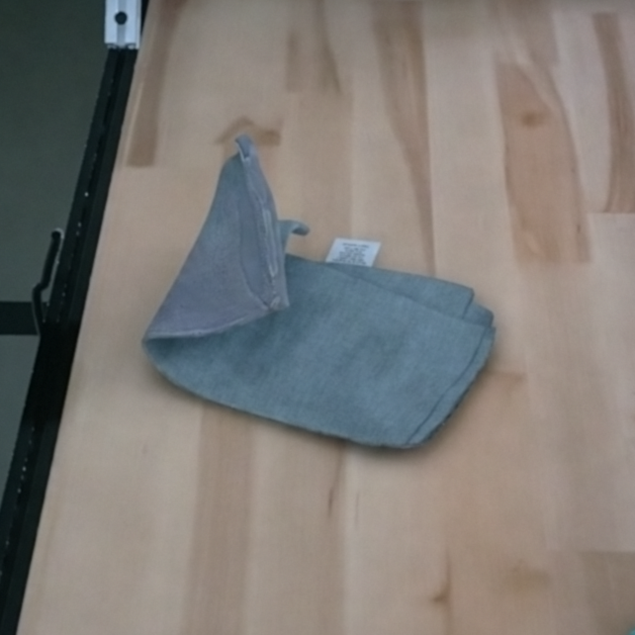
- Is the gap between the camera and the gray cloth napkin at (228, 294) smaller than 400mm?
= Nope.
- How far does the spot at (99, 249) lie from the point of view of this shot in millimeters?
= 951
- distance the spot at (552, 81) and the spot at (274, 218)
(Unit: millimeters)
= 304
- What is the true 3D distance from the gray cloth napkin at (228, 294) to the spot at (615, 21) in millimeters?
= 431
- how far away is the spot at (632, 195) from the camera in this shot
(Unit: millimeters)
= 991
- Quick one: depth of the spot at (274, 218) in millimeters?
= 860
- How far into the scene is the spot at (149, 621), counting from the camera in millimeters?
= 740
